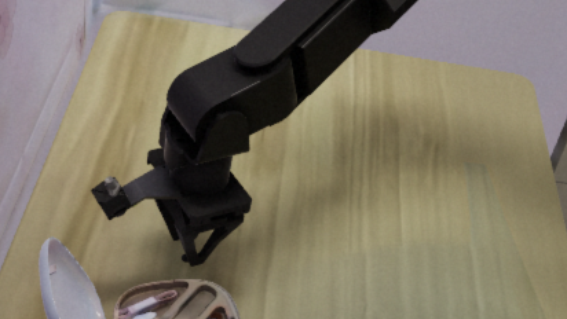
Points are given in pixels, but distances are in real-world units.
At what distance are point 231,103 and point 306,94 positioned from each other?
0.315 ft

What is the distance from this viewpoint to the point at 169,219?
95.8 centimetres

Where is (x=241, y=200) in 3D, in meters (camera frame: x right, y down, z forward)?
(-0.039, 0.038, 0.894)

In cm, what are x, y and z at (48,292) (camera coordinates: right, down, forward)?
(-18.8, 10.7, 75.9)

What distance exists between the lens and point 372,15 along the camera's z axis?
930mm

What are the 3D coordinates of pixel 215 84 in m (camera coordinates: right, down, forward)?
(-0.060, -0.066, 0.839)

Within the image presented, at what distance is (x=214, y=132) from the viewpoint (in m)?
0.829

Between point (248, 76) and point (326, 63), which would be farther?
point (326, 63)

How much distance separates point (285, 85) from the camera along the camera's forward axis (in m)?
0.856

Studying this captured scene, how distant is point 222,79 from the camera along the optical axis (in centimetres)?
84.2

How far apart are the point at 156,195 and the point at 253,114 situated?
0.387 ft

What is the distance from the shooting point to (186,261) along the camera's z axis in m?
0.980

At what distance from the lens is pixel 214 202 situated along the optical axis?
34.81 inches

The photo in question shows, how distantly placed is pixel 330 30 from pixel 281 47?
0.060 metres

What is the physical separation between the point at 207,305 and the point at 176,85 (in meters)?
0.209

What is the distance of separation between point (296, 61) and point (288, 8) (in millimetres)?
49

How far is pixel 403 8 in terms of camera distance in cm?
93.0

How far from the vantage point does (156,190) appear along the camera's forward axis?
0.879 m

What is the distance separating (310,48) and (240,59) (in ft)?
0.222

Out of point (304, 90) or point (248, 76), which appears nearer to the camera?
point (248, 76)

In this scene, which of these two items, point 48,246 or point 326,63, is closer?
point 48,246
